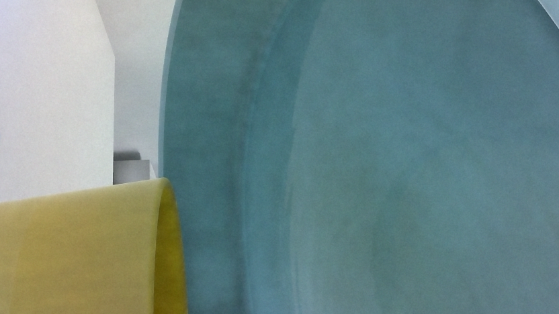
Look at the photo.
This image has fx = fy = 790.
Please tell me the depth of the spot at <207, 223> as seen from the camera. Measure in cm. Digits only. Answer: 22.6
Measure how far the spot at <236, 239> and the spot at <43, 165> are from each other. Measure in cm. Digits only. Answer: 20.2
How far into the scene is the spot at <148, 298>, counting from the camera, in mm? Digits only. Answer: 121
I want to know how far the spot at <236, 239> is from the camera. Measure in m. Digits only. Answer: 0.226
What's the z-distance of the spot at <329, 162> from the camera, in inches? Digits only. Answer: 6.7
